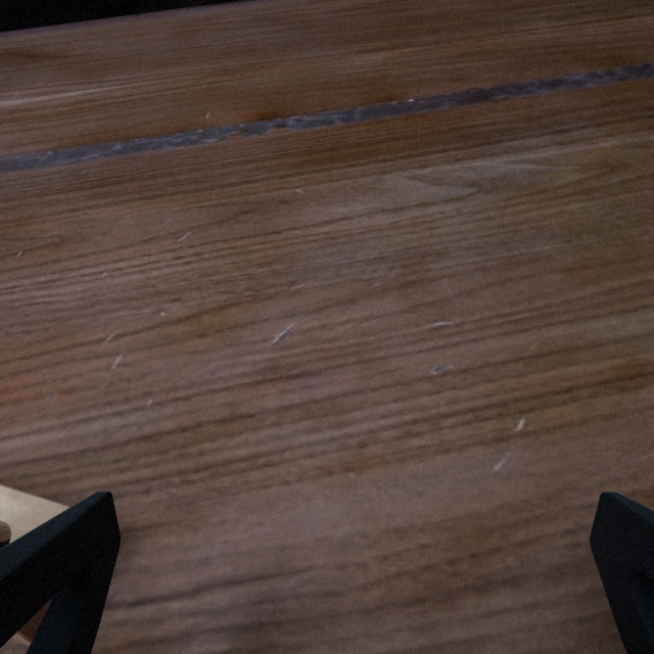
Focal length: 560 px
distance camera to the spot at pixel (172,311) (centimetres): 24
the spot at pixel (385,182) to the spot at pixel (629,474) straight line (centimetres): 19
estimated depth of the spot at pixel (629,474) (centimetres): 18
